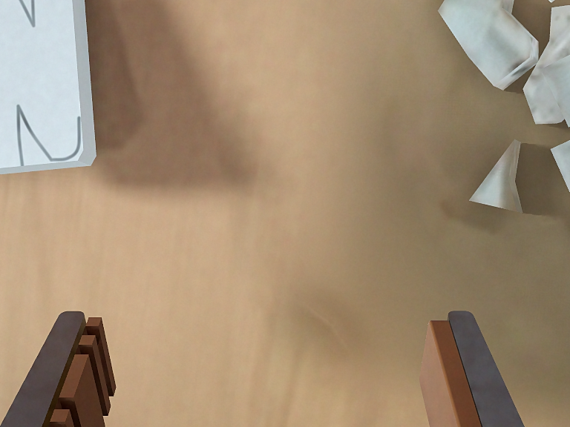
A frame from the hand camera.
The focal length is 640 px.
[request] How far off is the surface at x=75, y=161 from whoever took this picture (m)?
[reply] About 0.196 metres
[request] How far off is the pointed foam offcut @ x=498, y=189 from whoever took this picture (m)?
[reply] About 0.211 metres
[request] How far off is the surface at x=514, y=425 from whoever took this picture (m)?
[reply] About 0.084 metres
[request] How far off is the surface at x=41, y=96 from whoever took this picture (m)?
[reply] About 0.196 metres
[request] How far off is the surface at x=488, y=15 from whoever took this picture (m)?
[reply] About 0.201 metres
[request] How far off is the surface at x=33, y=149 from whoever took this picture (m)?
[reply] About 0.195 metres
